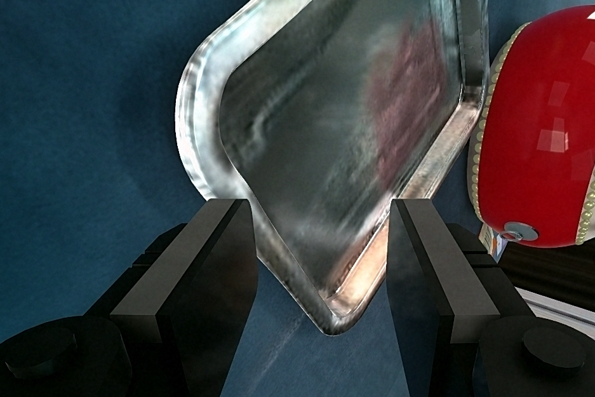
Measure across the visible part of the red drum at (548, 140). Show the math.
Real size ≈ 21.0 cm
Opposite edges: (516, 242), (592, 5)
Size in the image = √((592 − 516)² + (242 − 5)²) = 249 px
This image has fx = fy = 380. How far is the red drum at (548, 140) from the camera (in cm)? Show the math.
Depth = focal length × real size / size in the image = 380 × 21.0 / 249 = 32.0 cm
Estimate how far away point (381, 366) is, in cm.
34.1
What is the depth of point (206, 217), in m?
0.064
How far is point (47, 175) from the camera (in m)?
0.106
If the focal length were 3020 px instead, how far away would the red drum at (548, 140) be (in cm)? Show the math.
Depth = focal length × real size / size in the image = 3020 × 21.0 / 249 = 254.7 cm
